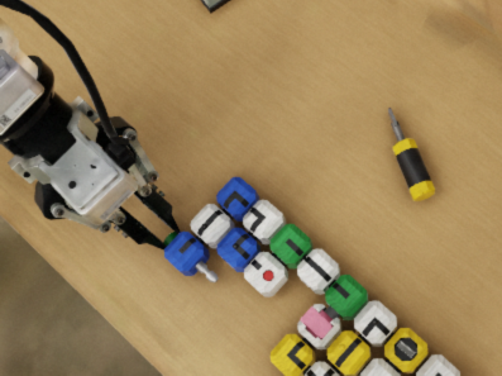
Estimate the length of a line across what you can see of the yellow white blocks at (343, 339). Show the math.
True size: about 11.0 cm
Opposite edges: (279, 342), (418, 336)
Size in pixels = sqrt((418 - 279)^2 + (342 - 336)^2) = 139 px
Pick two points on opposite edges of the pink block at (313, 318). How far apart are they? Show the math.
True size: about 2.4 cm
Opposite edges: (306, 311), (327, 332)
Size in pixels = sqrt((327 - 306)^2 + (332 - 311)^2) = 30 px
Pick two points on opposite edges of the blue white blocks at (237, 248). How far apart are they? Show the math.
True size: about 9.4 cm
Opposite edges: (199, 212), (279, 288)
Size in pixels = sqrt((279 - 199)^2 + (288 - 212)^2) = 110 px
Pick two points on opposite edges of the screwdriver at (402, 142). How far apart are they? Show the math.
True size: about 8.8 cm
Opposite edges: (389, 107), (425, 198)
Size in pixels = sqrt((425 - 389)^2 + (198 - 107)^2) = 98 px
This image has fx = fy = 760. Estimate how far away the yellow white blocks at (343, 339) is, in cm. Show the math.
Depth = focal length * true size / size in pixels = 760 * 11.0 / 139 = 60.1 cm
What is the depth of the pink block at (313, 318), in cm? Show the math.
Depth = focal length * true size / size in pixels = 760 * 2.4 / 30 = 60.8 cm
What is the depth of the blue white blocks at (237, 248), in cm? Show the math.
Depth = focal length * true size / size in pixels = 760 * 9.4 / 110 = 64.9 cm
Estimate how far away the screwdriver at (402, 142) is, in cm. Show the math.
Depth = focal length * true size / size in pixels = 760 * 8.8 / 98 = 68.2 cm
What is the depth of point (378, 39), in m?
0.717
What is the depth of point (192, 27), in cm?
74.2
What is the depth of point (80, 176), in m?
0.517
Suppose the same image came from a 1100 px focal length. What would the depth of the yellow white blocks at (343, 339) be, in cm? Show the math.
Depth = focal length * true size / size in pixels = 1100 * 11.0 / 139 = 87.1 cm
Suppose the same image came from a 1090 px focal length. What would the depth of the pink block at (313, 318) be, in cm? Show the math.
Depth = focal length * true size / size in pixels = 1090 * 2.4 / 30 = 87.2 cm
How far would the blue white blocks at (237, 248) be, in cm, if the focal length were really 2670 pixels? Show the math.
Depth = focal length * true size / size in pixels = 2670 * 9.4 / 110 = 228.2 cm
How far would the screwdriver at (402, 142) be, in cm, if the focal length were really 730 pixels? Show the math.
Depth = focal length * true size / size in pixels = 730 * 8.8 / 98 = 65.6 cm
